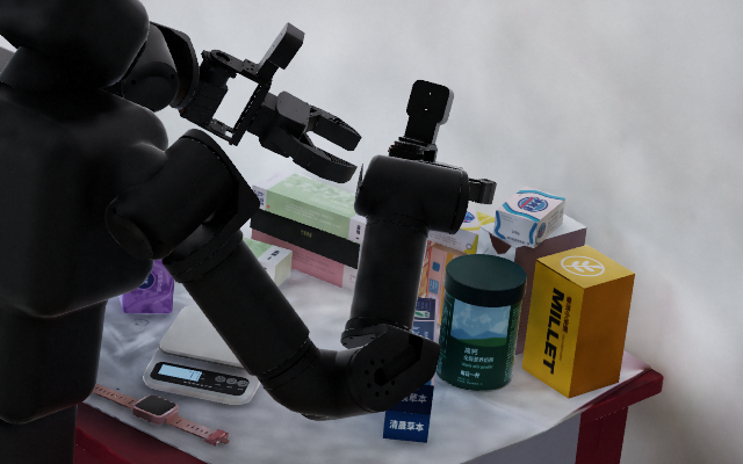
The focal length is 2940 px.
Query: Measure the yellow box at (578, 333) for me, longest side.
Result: Approx. 0.20m.
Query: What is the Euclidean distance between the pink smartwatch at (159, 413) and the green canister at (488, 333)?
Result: Approx. 0.44m.
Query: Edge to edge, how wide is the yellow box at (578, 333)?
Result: Approx. 0.13m.
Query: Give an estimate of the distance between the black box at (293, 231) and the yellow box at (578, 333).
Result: Approx. 0.48m.
